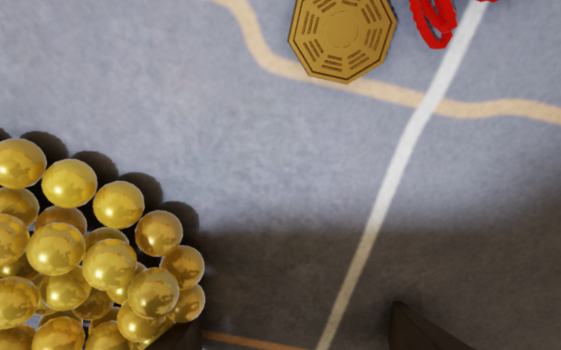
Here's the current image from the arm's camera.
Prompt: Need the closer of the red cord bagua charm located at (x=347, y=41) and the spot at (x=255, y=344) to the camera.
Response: red cord bagua charm located at (x=347, y=41)

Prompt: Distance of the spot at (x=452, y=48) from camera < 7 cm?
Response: no

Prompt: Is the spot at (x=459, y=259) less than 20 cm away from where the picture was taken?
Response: yes

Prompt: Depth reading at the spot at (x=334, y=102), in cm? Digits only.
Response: 9.1

